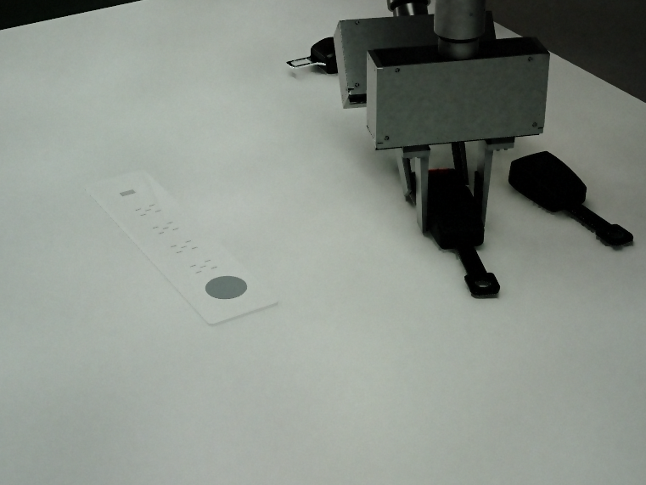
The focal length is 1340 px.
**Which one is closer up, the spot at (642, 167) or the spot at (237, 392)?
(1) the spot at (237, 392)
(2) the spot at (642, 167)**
(1) the spot at (237, 392)

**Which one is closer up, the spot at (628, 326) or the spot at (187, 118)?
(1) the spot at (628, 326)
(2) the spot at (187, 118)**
(1) the spot at (628, 326)

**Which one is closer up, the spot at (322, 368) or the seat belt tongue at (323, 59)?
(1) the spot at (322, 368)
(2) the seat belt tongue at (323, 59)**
(1) the spot at (322, 368)

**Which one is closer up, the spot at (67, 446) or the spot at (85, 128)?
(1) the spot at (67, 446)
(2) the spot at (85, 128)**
(1) the spot at (67, 446)

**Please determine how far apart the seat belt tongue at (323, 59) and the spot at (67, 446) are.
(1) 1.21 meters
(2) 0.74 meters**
(2) 0.74 meters

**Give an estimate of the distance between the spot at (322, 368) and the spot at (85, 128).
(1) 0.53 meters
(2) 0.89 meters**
(1) 0.53 meters

